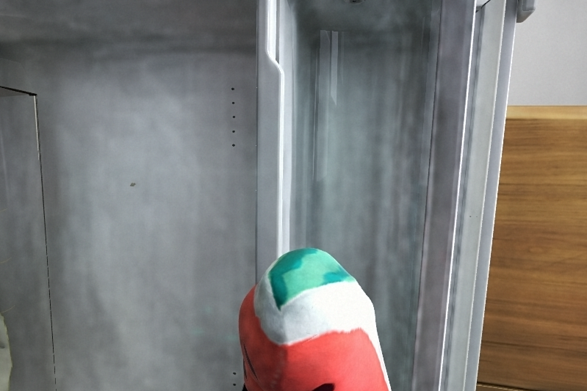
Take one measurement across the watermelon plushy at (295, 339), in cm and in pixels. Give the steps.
Real size ≈ 4.5 cm
Edges: (241, 346), (376, 331)
Size in pixels = √((376 - 241)² + (346 - 331)²) = 136 px
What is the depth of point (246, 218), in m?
0.325
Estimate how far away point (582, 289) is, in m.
0.410
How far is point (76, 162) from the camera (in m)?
0.350
